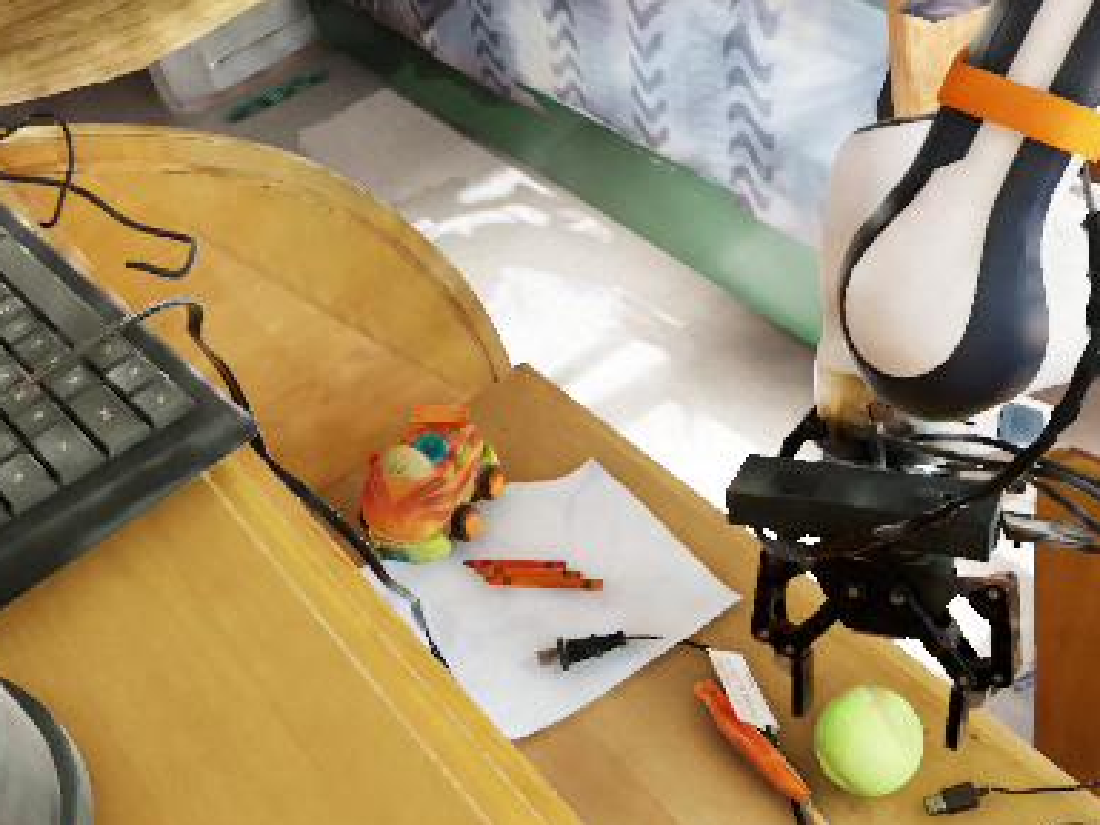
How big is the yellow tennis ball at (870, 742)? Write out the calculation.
True size ≈ 6.0 cm
Opposite edges: (830, 702), (906, 779)
Apparent size = sqrt((906 - 830)^2 + (779 - 702)^2) = 108 px
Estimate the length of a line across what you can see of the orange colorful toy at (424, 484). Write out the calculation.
True size ≈ 11.7 cm
Opposite edges: (360, 522), (490, 446)
Apparent size = sqrt((490 - 360)^2 + (522 - 446)^2) = 151 px
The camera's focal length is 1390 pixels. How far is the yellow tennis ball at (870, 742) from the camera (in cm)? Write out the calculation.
Distance = focal length * true size / apparent size = 1390 * 6.0 / 108 = 77.2 cm
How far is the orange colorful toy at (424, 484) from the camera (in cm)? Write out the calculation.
Distance = focal length * true size / apparent size = 1390 * 11.7 / 151 = 107.7 cm
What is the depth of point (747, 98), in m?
2.004
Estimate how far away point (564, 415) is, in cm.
114.4
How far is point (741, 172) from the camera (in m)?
2.089
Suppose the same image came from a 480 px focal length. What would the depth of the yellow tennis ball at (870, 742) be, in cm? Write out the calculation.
Distance = focal length * true size / apparent size = 480 * 6.0 / 108 = 26.7 cm
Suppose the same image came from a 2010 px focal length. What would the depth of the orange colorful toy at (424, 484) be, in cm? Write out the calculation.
Distance = focal length * true size / apparent size = 2010 * 11.7 / 151 = 155.7 cm
